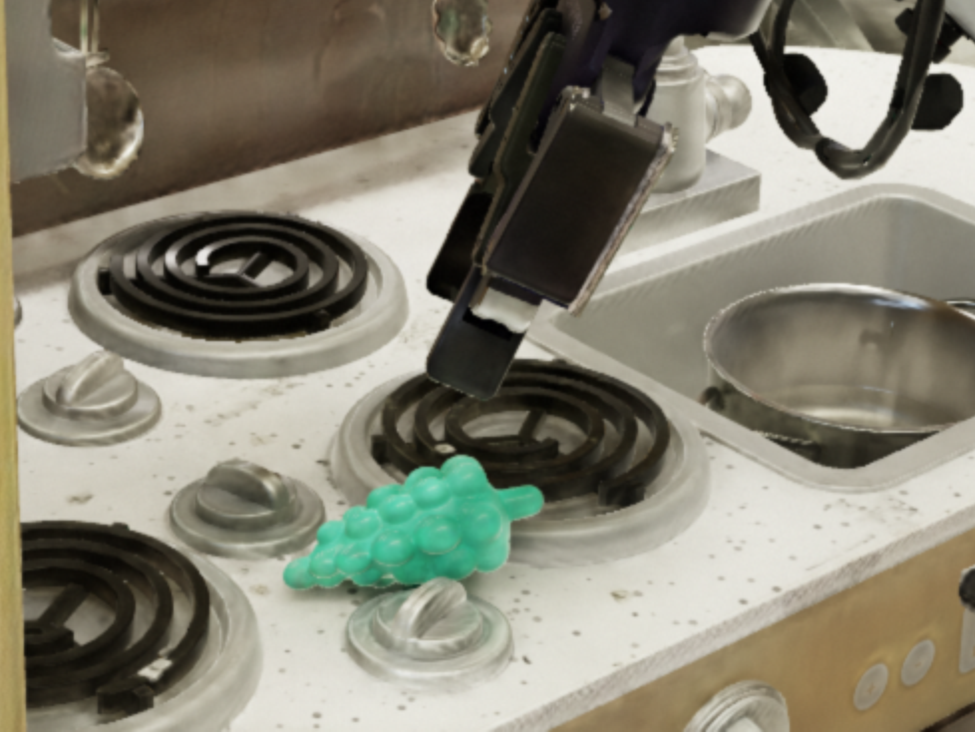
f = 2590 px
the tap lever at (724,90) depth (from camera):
1.134 m
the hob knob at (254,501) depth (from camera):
0.872 m
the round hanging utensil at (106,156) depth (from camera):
1.016 m
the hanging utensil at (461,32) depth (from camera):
1.132 m
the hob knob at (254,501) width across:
0.024 m
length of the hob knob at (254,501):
0.034 m
